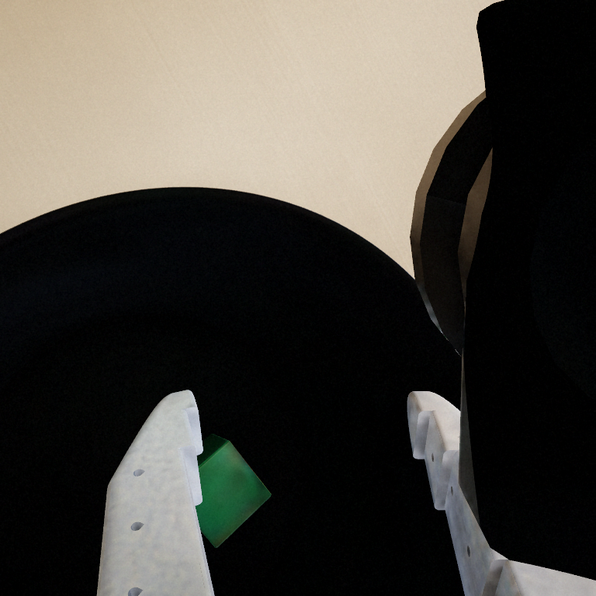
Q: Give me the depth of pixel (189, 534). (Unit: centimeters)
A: 7.9
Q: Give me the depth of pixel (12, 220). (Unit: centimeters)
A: 17.3
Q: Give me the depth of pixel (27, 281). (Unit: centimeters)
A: 11.4
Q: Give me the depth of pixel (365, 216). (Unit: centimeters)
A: 21.8
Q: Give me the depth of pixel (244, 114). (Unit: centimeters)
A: 20.4
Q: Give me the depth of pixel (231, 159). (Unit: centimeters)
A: 20.1
